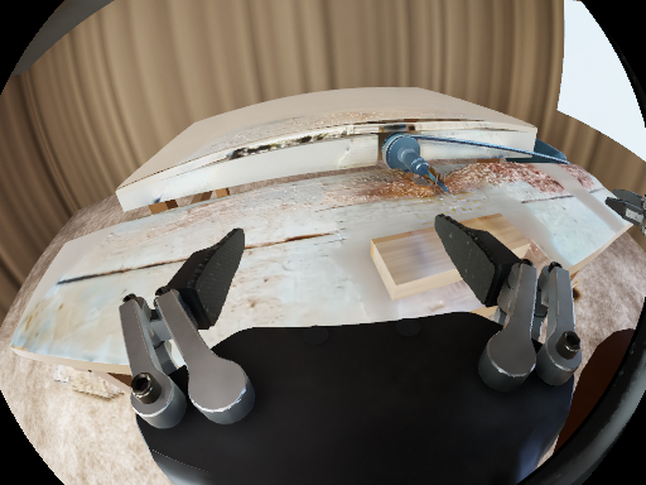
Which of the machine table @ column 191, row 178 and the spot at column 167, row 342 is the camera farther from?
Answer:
the machine table @ column 191, row 178
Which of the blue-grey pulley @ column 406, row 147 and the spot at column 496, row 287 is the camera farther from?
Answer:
the blue-grey pulley @ column 406, row 147
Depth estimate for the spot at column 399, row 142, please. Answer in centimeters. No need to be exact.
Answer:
about 53 centimeters
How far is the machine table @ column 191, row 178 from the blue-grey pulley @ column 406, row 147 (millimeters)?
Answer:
about 545 millimeters
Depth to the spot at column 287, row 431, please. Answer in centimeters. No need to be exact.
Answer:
about 3 centimeters
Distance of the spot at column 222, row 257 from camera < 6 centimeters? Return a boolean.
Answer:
false
